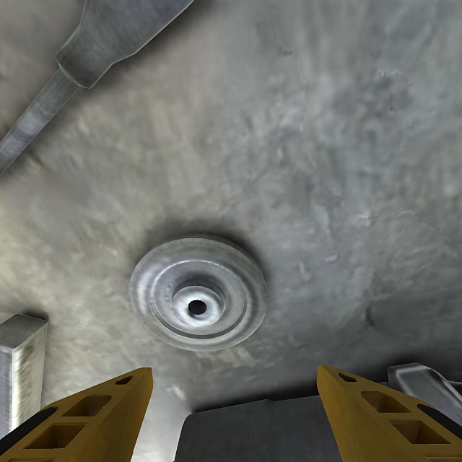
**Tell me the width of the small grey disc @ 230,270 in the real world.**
approximately 9.6 centimeters

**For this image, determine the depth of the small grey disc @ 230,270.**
approximately 11.6 centimeters

